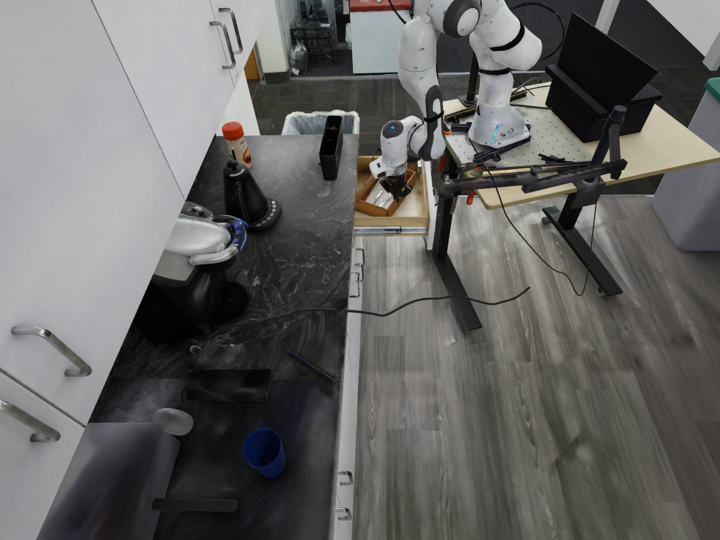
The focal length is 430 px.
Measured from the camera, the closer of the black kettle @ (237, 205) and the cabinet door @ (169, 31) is the cabinet door.
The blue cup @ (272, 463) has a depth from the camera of 3 feet.
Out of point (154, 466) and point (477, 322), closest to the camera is point (154, 466).
